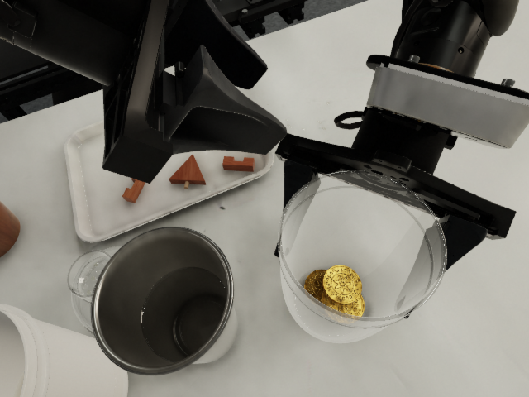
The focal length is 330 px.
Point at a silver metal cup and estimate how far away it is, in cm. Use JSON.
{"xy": [183, 281], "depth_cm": 26.6}
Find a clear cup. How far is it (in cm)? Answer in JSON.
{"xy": [369, 235], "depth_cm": 25.2}
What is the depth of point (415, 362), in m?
0.276
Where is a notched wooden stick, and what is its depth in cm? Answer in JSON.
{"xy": [131, 196], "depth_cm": 37.7}
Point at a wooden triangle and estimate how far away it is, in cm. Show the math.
Position in the image: (192, 168)
Endpoints: (170, 182), (199, 169)
Apparent span = sqrt((199 - 170)^2 + (182 - 169)^2) = 32 px
True span ≈ 3.8 cm
Distance = focal length * true span / apparent span = 330 * 3.8 / 32 = 39.2 cm
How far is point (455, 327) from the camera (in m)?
0.285
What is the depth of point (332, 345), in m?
0.290
